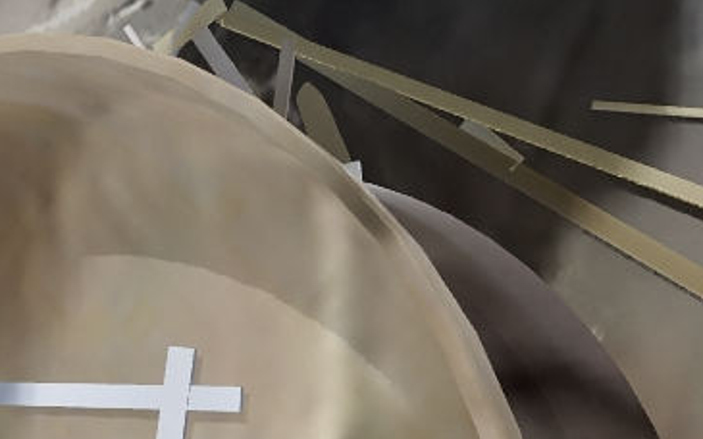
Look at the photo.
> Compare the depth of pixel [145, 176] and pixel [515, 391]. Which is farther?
Pixel [145, 176] is farther.
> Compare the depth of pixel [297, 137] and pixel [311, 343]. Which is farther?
Pixel [311, 343] is farther.
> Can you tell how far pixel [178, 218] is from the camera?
It's about 191 millimetres away.
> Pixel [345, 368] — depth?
Somewhere near 175 millimetres.
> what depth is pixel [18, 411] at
Looks like 199 millimetres.
